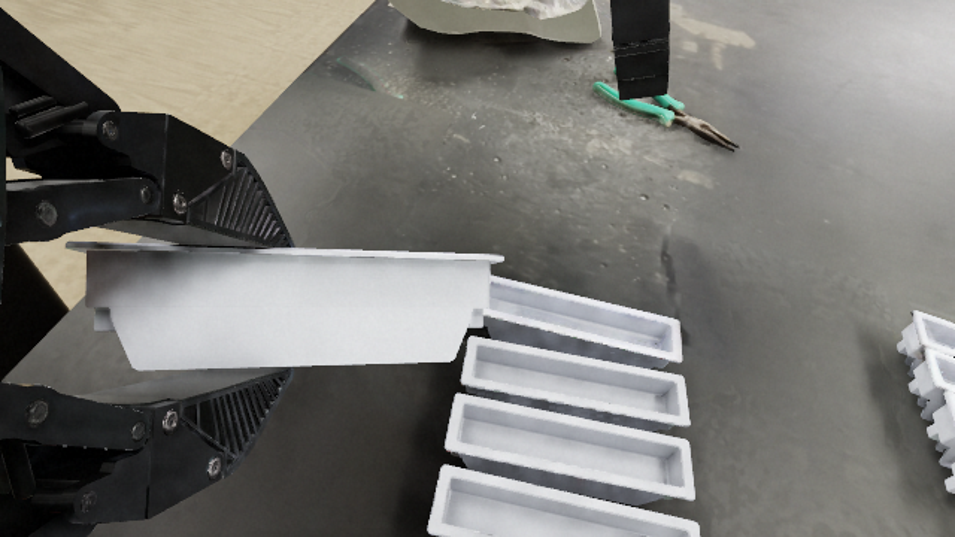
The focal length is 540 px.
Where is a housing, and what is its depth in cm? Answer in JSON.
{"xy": [305, 311], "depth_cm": 17.9}
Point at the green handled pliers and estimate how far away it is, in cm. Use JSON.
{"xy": [675, 111], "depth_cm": 59.4}
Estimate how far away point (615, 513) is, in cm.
27.7
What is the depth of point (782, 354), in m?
0.407
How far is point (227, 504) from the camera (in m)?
0.291
